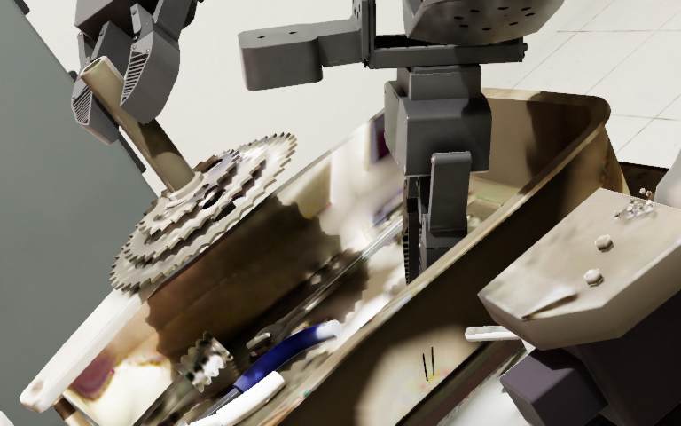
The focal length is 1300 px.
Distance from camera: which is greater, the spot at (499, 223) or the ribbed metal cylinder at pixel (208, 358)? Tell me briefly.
It would be the ribbed metal cylinder at pixel (208, 358).

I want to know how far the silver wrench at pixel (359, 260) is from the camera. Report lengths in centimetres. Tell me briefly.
About 101 centimeters from the camera.

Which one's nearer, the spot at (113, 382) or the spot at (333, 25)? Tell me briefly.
That's the spot at (333, 25).

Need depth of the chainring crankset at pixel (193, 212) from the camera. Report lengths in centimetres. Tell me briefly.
I'd say 91 centimeters.

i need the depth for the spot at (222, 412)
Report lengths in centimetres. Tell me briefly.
I'd say 91 centimeters.

